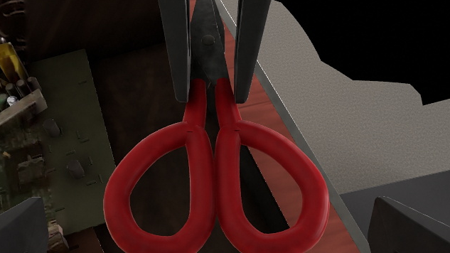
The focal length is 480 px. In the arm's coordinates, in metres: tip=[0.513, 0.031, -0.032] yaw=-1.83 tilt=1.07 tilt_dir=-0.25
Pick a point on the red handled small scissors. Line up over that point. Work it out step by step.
Red handled small scissors: pixel (209, 186)
Spot straight below the gripper: (208, 226)
Error right in the image: about 0.000 m
Error up in the image: about 0.012 m
Image right, in the arm's axes = (cos(yaw), sin(yaw)) = (cos(-1.83), sin(-1.83)) = (-0.256, -0.967)
Image up, in the arm's axes = (-sin(yaw), cos(yaw)) = (0.967, -0.256)
Move = error right * image right + error up * image up = 0.000 * (-0.256, -0.967) + 0.012 * (0.967, -0.256) = (0.012, -0.003) m
Target = tip + move = (0.513, 0.031) + (0.012, -0.003) = (0.525, 0.028) m
Length of the move = sqrt(0.012^2 + (-0.003)^2) = 0.012 m
Lined up already (within 0.02 m)? 0.012 < 0.02, so yes
